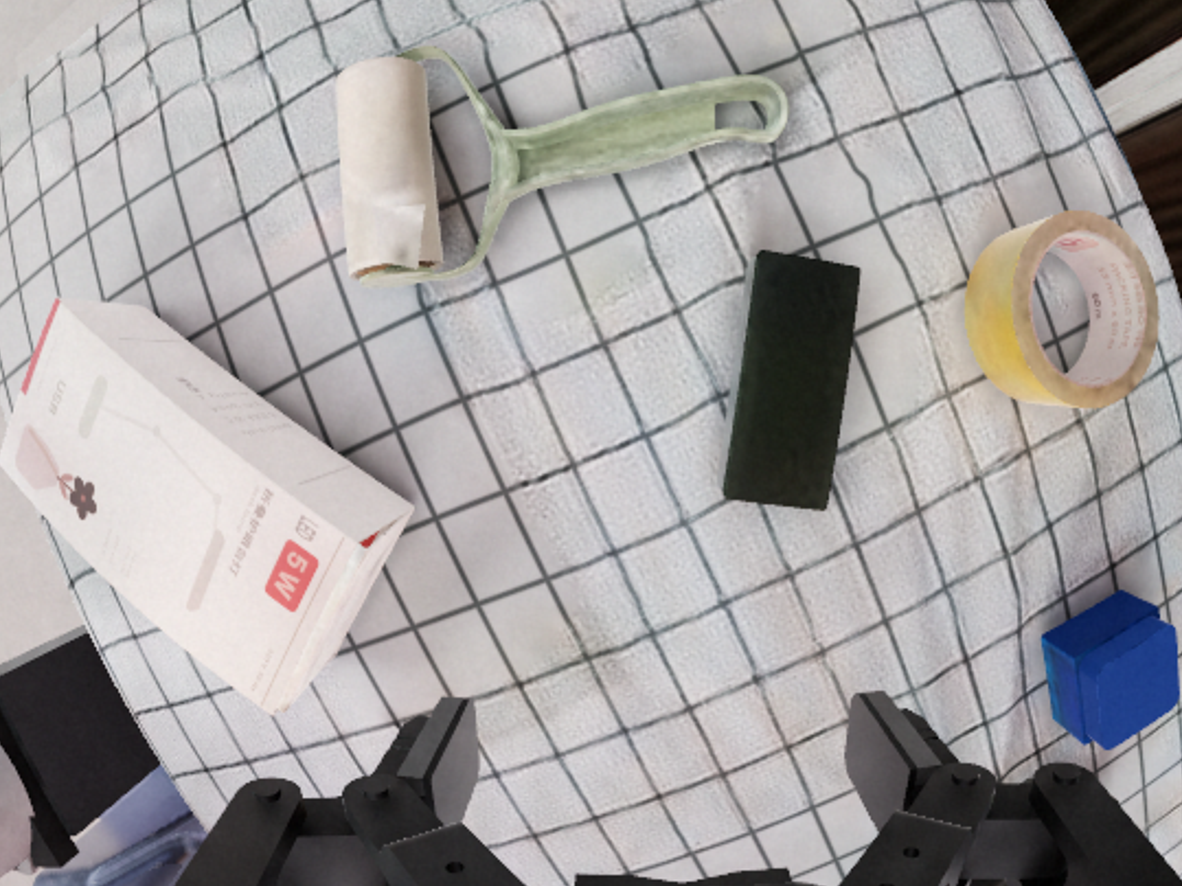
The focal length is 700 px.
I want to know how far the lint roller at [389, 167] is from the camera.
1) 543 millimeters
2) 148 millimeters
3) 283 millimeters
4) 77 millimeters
3

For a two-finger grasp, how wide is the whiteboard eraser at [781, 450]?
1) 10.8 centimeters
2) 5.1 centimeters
2

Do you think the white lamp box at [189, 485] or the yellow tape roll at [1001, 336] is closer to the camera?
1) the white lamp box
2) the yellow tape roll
1

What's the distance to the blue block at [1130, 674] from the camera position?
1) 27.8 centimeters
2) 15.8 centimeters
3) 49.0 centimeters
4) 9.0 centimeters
1

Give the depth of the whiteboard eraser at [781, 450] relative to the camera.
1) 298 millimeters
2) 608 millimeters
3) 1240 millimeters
1

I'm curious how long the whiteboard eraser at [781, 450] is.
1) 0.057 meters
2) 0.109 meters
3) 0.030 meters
2

